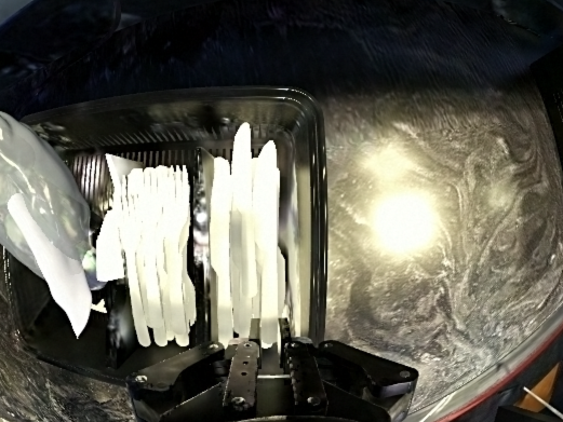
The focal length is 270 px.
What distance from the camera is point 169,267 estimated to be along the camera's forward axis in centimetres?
20.8

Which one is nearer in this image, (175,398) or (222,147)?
(175,398)

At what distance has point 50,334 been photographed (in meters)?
0.185

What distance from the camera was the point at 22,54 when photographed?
188mm

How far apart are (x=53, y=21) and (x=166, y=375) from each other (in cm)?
38.3

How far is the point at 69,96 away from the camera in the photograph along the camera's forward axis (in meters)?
0.240

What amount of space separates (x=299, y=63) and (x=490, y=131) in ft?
0.929

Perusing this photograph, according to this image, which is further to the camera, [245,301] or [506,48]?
[506,48]

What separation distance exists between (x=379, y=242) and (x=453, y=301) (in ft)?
0.451

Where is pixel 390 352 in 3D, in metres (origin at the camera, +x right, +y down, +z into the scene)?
(0.128, 0.163, 0.262)

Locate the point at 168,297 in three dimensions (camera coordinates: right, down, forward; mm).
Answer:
(-99, 77, 212)

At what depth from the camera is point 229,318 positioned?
0.206 metres

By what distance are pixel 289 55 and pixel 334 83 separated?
0.198 ft

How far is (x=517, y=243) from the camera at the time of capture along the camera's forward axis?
0.936ft

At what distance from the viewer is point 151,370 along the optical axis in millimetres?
95

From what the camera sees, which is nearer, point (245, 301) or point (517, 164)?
point (245, 301)

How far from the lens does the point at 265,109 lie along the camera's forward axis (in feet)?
0.633
